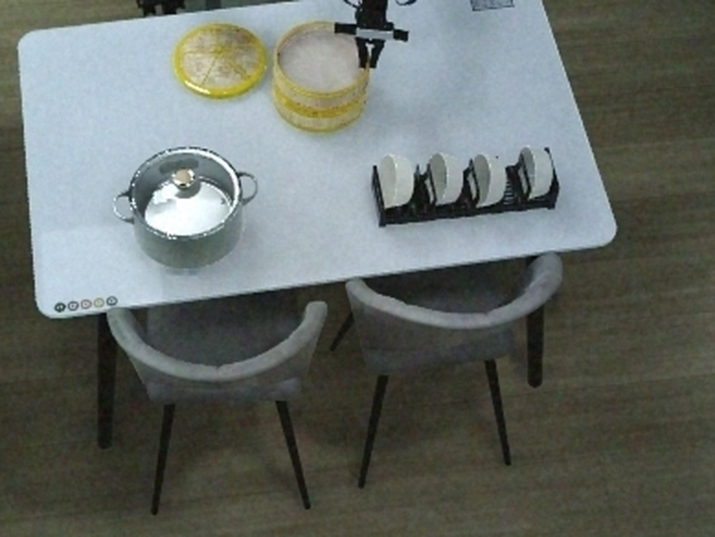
[INFO] est. distance the cookware at column 160, row 184 to the black bowl rack at column 453, row 210: 0.6 m
[INFO] the chair at column 473, row 319 distance to camera: 2.7 m
[INFO] depth reading for the cookware at column 160, row 184: 2.8 m
[INFO] distance camera to the bamboo steamer basket at column 287, row 87: 3.0 m
[INFO] d(the chair at column 473, row 319, the bamboo steamer basket at column 287, row 87): 0.7 m
